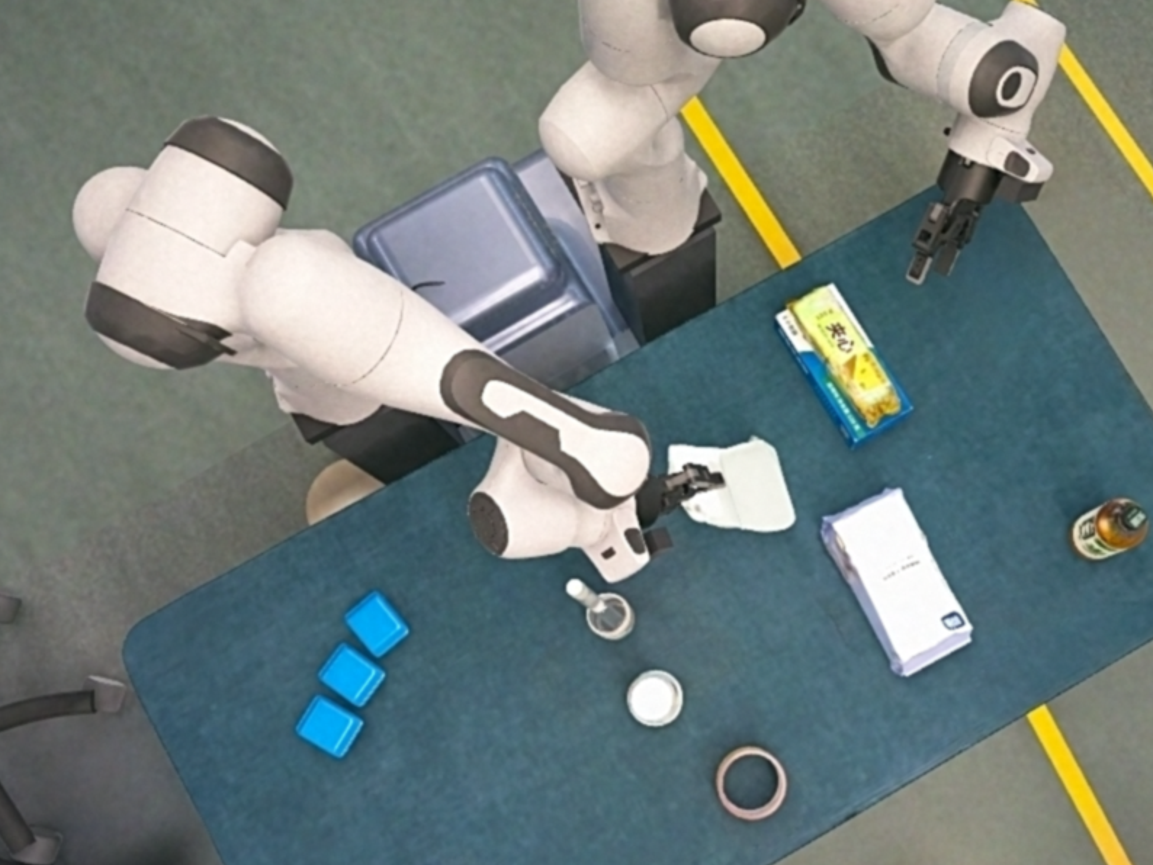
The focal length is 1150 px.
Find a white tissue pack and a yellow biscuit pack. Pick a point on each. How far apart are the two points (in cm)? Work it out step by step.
White tissue pack: at (886, 542), depth ≈ 150.3 cm
Yellow biscuit pack: at (869, 392), depth ≈ 155.2 cm
Offset across the image ≈ 20.1 cm
Depth offset = 155.2 - 150.3 = 4.9 cm
Total distance = √(offset across the image² + depth offset²) = √(20.1² + 4.9²) = 20.7 cm
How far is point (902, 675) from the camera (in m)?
1.54
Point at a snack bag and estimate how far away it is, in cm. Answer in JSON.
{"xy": [750, 482], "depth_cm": 148.9}
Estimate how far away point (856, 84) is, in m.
2.53
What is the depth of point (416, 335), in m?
1.01
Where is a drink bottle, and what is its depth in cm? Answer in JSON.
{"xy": [1105, 542], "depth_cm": 148.4}
